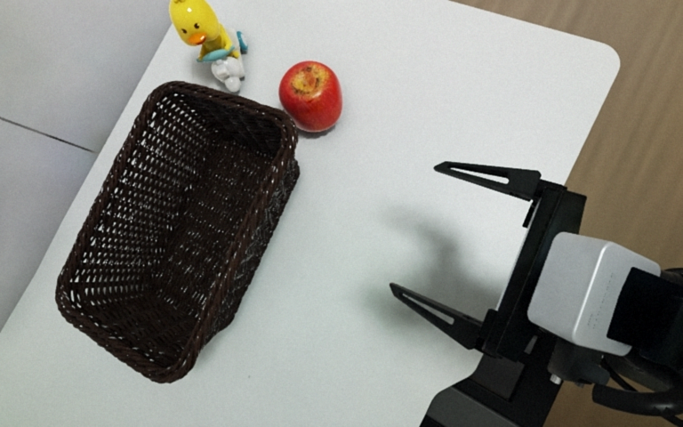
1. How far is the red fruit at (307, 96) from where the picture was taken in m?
0.380
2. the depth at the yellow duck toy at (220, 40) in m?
0.438
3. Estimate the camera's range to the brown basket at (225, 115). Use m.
0.393
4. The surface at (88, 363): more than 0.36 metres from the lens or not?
Yes.
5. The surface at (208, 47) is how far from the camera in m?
0.440
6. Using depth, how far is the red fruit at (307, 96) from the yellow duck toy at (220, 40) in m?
0.162
